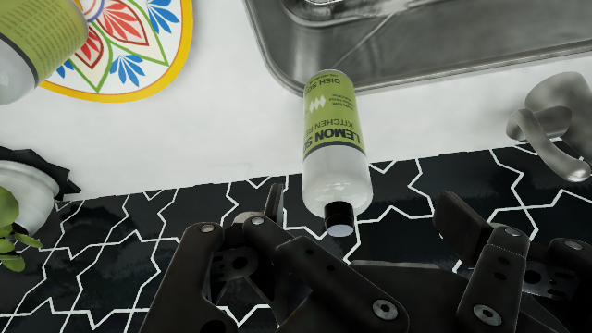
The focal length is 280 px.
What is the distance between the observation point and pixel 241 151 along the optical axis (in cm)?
44.8

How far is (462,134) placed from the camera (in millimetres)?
407

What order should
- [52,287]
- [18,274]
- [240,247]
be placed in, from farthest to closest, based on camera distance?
[18,274], [52,287], [240,247]

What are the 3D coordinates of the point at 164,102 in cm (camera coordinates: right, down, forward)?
(-17.8, -8.7, 37.8)

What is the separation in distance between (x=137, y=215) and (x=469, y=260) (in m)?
0.531

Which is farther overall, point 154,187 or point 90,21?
point 154,187

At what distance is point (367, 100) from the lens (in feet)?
1.202

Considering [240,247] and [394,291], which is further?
[240,247]

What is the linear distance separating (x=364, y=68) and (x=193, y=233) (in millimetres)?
365

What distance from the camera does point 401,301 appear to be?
3.14 inches

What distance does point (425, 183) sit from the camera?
41.3 cm

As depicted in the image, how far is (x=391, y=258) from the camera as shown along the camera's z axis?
1.167 feet

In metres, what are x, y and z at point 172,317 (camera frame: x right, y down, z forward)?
(-0.030, 0.037, 0.069)

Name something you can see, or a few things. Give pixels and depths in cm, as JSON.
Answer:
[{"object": "dish soap bottle", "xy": [339, 114], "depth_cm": 27.5}, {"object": "black star-shaped slab", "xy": [31, 156], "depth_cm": 46.0}]

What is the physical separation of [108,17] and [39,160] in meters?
0.329

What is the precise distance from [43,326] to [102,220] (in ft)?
0.571

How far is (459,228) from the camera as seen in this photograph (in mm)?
135

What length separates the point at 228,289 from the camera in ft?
1.243
